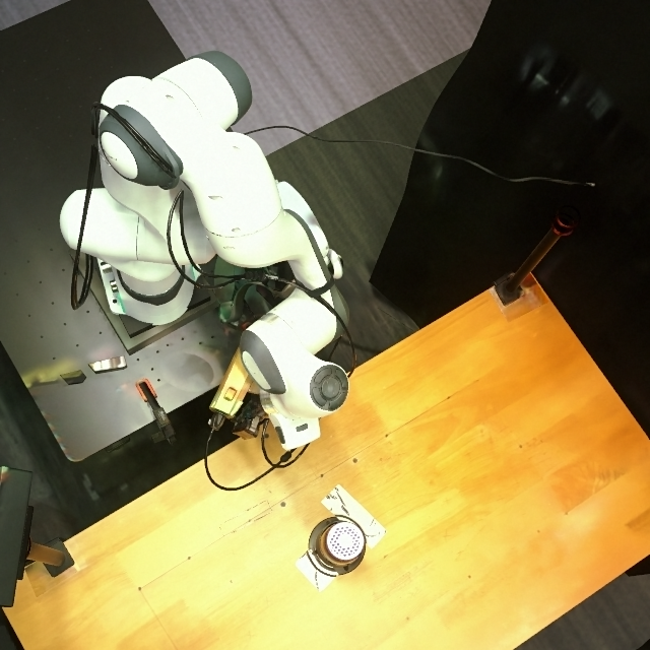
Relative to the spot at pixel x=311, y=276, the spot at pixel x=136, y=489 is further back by 123cm.
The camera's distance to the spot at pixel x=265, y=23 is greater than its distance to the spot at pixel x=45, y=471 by 45cm.
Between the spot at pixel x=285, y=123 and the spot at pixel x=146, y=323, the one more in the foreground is the spot at pixel x=146, y=323.
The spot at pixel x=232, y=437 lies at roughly 280cm from the camera.
